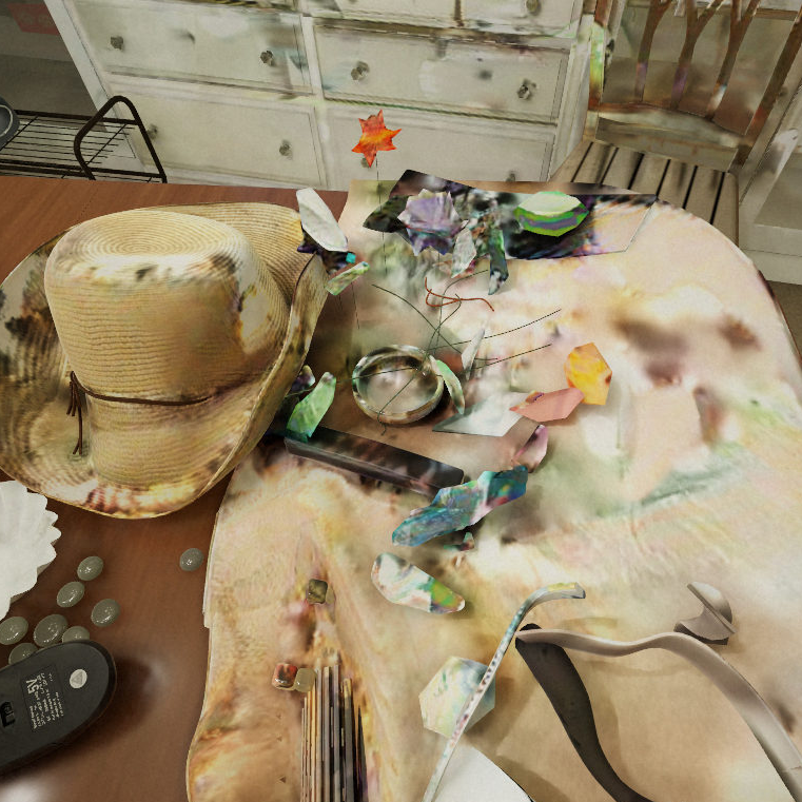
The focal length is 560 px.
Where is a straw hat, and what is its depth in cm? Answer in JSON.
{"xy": [135, 399], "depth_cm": 40.5}
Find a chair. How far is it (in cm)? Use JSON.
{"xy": [716, 197], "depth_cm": 123.7}
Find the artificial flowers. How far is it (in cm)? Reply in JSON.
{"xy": [415, 216], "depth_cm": 52.5}
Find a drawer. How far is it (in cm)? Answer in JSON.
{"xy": [255, 42], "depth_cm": 148.7}
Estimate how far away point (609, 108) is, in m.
1.324
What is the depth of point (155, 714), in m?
0.362
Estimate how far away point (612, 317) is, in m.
0.561
